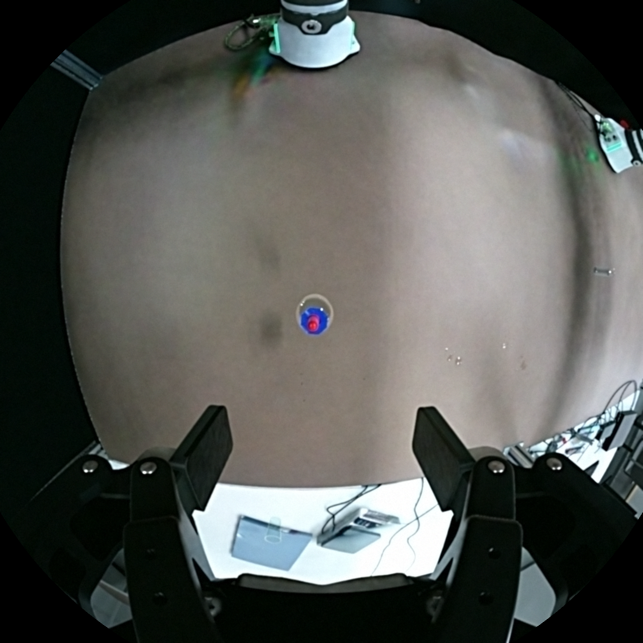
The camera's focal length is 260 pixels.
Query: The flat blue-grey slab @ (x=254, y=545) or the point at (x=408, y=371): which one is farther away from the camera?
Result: The flat blue-grey slab @ (x=254, y=545)
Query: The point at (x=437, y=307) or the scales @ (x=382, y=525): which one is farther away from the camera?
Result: The scales @ (x=382, y=525)
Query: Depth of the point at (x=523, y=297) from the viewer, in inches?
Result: Approx. 17.7 in
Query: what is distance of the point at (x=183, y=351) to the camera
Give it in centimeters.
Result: Approx. 45.8 cm
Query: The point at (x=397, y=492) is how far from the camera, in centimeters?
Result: Approx. 54.5 cm
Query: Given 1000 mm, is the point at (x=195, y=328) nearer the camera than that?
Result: Yes
